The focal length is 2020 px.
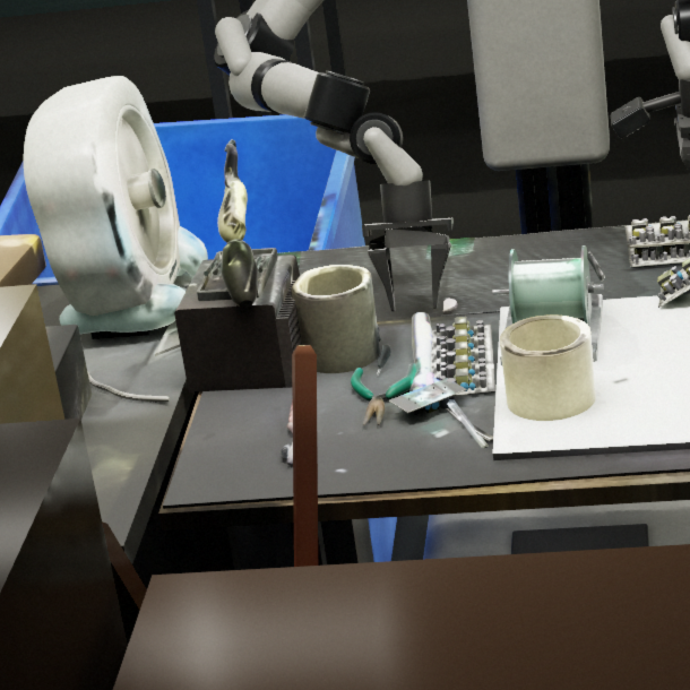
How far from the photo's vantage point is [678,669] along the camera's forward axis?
1.244 meters

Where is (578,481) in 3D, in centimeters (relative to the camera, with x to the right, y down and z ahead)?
(22.9, 13.4, 198.2)

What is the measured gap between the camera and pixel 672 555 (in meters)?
1.363

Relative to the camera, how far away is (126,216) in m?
2.327

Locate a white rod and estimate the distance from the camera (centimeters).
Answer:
[422,321], 232.2 centimeters

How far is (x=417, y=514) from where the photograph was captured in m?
2.000

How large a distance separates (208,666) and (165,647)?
0.042 meters

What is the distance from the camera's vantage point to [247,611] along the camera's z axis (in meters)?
1.368

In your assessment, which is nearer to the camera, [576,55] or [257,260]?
[257,260]

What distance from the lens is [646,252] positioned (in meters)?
2.421

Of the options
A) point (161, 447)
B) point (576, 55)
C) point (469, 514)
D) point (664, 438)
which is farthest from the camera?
point (469, 514)

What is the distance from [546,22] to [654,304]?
51.1 cm

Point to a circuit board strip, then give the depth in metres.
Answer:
[467,354], 2.235 metres

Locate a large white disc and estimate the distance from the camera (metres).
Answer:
(86, 164), 2.285 metres

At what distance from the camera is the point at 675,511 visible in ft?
9.847

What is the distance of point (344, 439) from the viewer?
2.116 metres

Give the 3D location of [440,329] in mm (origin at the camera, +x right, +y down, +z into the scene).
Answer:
(108, -17, 2294)

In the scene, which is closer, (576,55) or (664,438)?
(664,438)

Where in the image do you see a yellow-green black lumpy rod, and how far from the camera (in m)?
[227,225], 2.233 m

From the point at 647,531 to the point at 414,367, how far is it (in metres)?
0.847

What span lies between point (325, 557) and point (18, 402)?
3.316ft
